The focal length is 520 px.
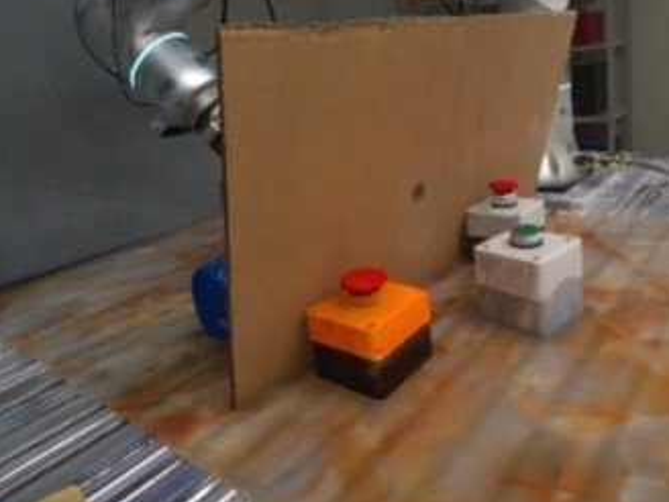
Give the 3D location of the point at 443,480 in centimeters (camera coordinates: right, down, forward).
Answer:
(6.7, 13.8, 32.9)

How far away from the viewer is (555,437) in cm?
34.5

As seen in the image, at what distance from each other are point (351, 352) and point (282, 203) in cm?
13.0

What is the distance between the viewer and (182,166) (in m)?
1.001

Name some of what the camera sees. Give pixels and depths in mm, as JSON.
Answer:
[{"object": "orange box", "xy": [392, 325], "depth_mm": 403}, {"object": "brown divider", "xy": [315, 149], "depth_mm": 373}]

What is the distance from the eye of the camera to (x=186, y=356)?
525 mm

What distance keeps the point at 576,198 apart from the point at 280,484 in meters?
0.615

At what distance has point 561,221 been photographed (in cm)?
72.1

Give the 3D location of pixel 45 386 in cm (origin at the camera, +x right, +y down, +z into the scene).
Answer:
(-27.1, 12.5, 51.4)

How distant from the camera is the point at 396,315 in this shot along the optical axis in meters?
0.406

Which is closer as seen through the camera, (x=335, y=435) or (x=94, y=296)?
(x=335, y=435)

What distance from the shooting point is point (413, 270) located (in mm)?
565

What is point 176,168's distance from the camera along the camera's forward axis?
991 millimetres

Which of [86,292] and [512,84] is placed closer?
[512,84]

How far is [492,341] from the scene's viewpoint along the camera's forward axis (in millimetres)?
462

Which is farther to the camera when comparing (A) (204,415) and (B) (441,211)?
(B) (441,211)

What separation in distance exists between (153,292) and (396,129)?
42.0 centimetres

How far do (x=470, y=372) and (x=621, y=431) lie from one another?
11.5 cm
